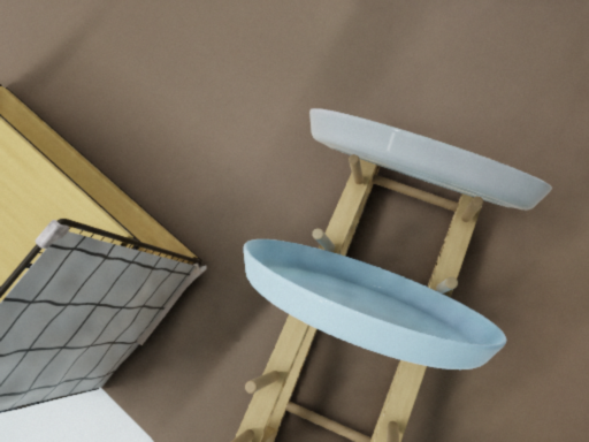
direct distance the grey plate near 402,152–point 408,288 ... 15.8 cm
distance point 24,326 to the wooden plate rack near 260,412 ... 18.3 cm
lens-to-point 10,427 distance ... 56.8 cm
viewer distance to the light blue plate near 333,296 ... 40.5 cm
distance from camera to the grey plate near 402,152 ... 35.3 cm
point 406,396 distance from lens ... 43.9 cm
depth reading for point 262,88 ... 58.2 cm
closer one (the wooden plate rack near 260,412, point 24,326) ... Point 24,326
